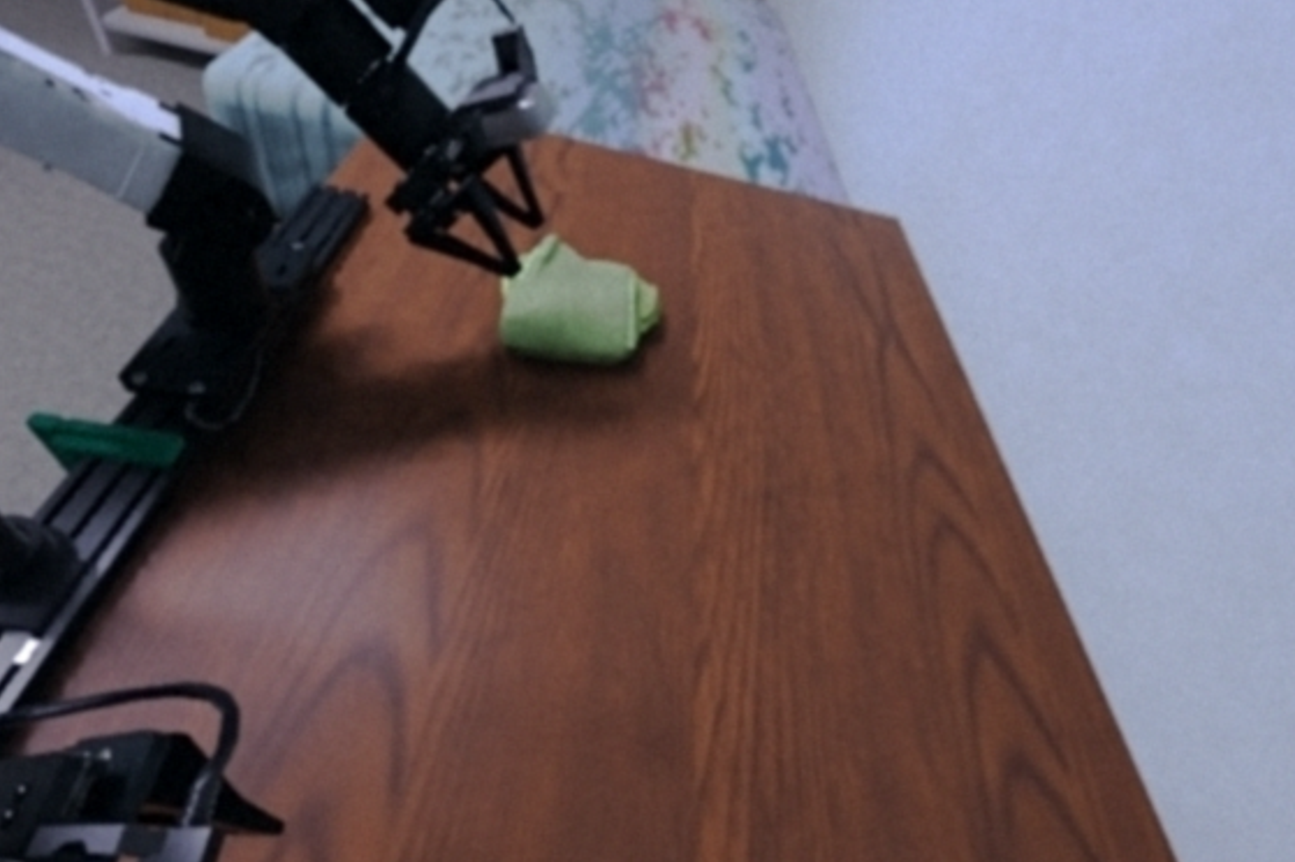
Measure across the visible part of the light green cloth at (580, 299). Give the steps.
True span ~ 16.4 cm
Opposite edges: (505, 293), (659, 307)
Span in pixels = sqrt((659 - 505)**2 + (307 - 293)**2) = 155 px
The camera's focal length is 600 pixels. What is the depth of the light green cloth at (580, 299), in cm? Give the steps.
Distance = focal length * true span / span in pixels = 600 * 16.4 / 155 = 63.5 cm
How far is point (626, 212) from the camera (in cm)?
80.7
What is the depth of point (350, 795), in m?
0.343
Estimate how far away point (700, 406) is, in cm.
60.1
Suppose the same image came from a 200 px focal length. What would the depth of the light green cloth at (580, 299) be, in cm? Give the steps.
Distance = focal length * true span / span in pixels = 200 * 16.4 / 155 = 21.2 cm
